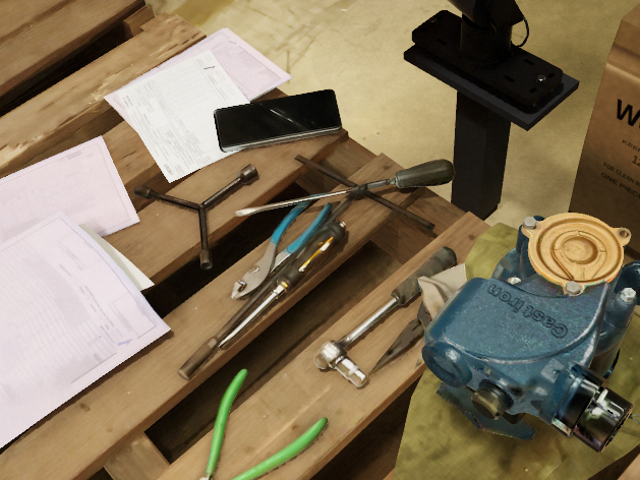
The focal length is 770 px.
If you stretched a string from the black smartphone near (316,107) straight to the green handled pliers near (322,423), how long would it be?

Approximately 444 mm.

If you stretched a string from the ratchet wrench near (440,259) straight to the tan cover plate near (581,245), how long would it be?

Approximately 227 mm.

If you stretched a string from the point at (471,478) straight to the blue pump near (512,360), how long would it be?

Approximately 195 mm.

